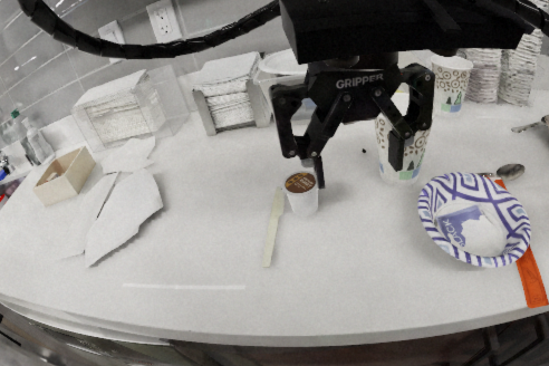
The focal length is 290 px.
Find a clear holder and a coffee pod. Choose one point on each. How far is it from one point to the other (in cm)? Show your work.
Clear holder: pixel (161, 107), depth ≈ 59.5 cm
Coffee pod: pixel (299, 188), depth ≈ 37.0 cm
Difference across the image ≈ 37.3 cm
Depth difference = 59.5 - 37.0 = 22.5 cm
Straight-line distance = √(difference across the image² + depth difference²) = √(37.3² + 22.5²) = 43.6 cm
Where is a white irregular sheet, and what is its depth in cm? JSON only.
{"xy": [109, 229], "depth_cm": 42.4}
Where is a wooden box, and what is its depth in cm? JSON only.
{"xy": [74, 173], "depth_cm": 55.0}
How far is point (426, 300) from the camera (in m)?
0.281
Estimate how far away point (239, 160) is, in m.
0.522
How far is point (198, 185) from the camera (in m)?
0.489
